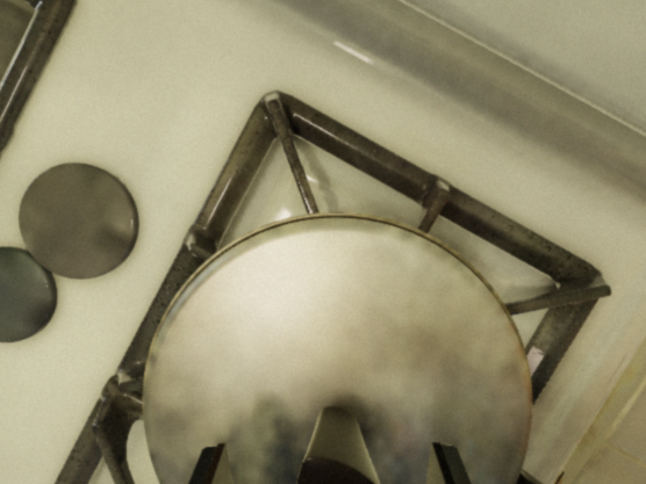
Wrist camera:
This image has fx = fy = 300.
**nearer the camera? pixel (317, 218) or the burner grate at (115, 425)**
pixel (317, 218)

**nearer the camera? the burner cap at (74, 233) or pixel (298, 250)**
pixel (298, 250)

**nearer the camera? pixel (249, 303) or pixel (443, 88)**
pixel (249, 303)

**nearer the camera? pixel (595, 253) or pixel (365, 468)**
pixel (365, 468)

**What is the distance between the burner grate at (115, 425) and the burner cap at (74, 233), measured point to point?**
5.1 inches

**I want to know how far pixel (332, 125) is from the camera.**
7.8 inches

